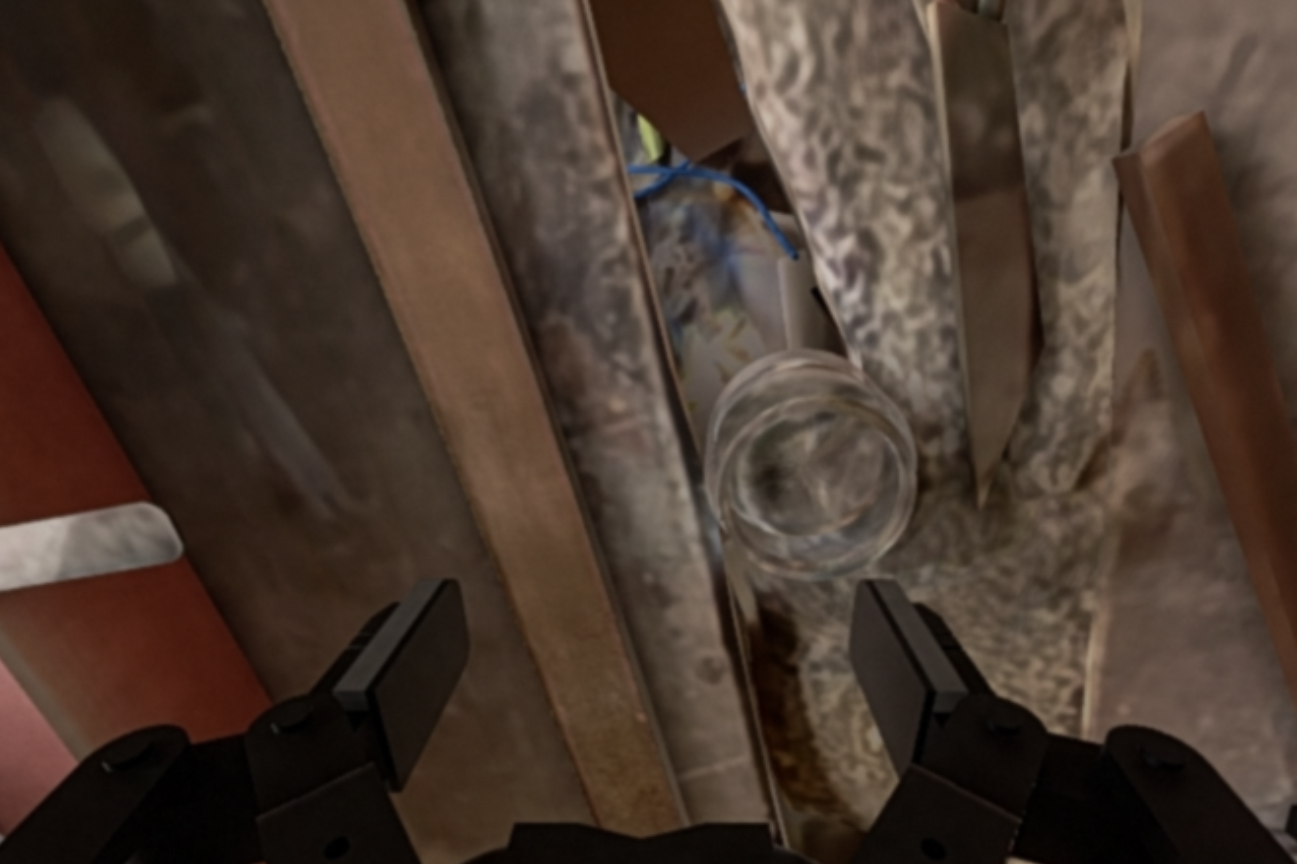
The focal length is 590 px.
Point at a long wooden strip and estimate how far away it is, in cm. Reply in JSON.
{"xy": [461, 365], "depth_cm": 23.1}
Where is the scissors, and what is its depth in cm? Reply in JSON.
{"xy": [1002, 294], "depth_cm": 21.4}
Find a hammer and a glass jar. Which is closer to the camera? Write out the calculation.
Hammer: at (1231, 370), depth ≈ 21.7 cm
Glass jar: at (796, 386), depth ≈ 19.4 cm
Comparison: 19.4 < 21.7
Closer to the camera: glass jar
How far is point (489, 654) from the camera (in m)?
0.290
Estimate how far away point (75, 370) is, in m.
0.248
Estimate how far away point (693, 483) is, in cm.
25.4
